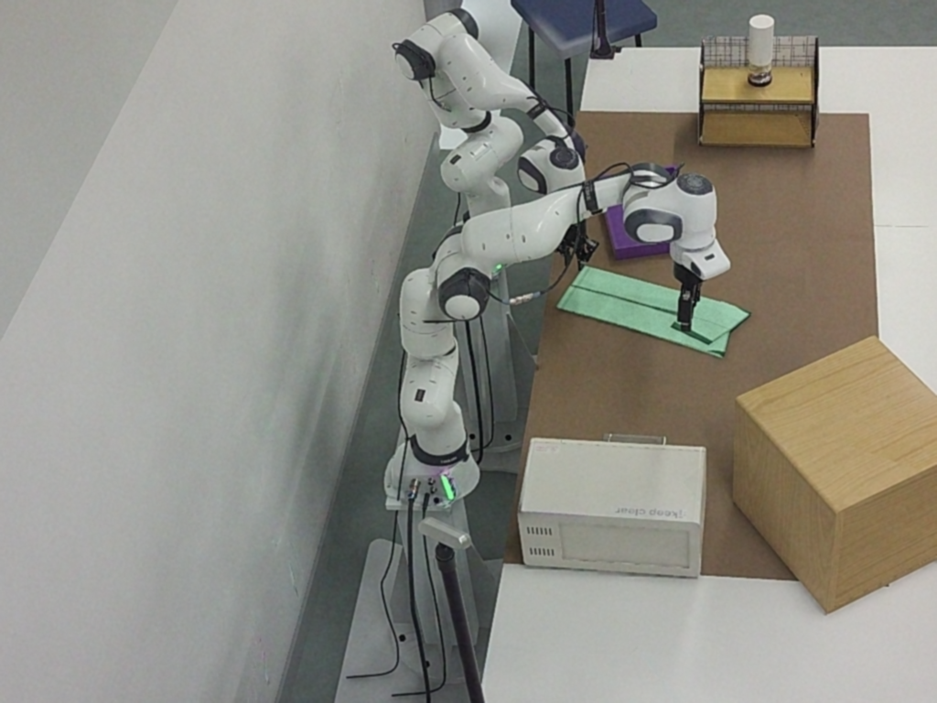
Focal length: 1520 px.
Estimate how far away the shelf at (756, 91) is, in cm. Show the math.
Actual span ≈ 32.8 cm
Edge pixels: (699, 91), (818, 91)
Span in pixels = 818 - 699 = 119 px
Depth = focal length × actual span / span in pixels = 1520 × 32.8 / 119 = 419.0 cm
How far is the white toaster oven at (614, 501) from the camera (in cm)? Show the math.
Actual span ≈ 37.0 cm
Edge pixels: (520, 495), (704, 508)
Span in pixels = √((704 - 520)² + (508 - 495)²) = 184 px
Depth = focal length × actual span / span in pixels = 1520 × 37.0 / 184 = 305.7 cm
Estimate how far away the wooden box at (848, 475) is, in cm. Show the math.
Actual span ≈ 47.0 cm
Edge pixels: (796, 370), (900, 578)
Span in pixels = √((900 - 796)² + (578 - 370)²) = 233 px
Depth = focal length × actual span / span in pixels = 1520 × 47.0 / 233 = 306.6 cm
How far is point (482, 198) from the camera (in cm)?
387.6
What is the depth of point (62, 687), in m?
2.635
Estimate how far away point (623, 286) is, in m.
3.761
